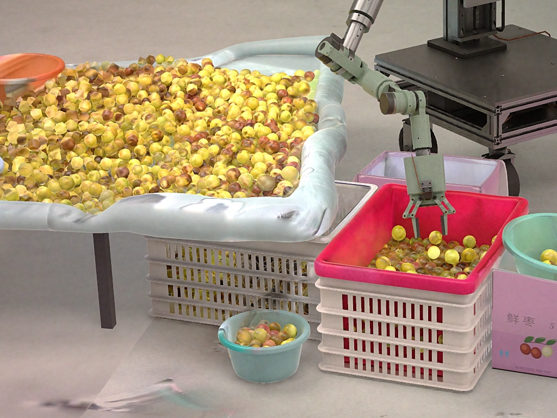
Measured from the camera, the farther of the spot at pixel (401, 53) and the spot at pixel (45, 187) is the spot at pixel (401, 53).
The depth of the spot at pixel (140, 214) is 13.3 ft.
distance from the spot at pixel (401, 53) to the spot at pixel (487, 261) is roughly 4.5 ft
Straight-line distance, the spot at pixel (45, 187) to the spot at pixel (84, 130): 1.3 ft.
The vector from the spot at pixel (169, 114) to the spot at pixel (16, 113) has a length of 1.6 ft.
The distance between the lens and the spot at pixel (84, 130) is 15.1 ft.
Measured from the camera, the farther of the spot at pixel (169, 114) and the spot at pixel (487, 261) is the spot at pixel (169, 114).
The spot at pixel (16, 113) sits 15.7 ft from the camera.
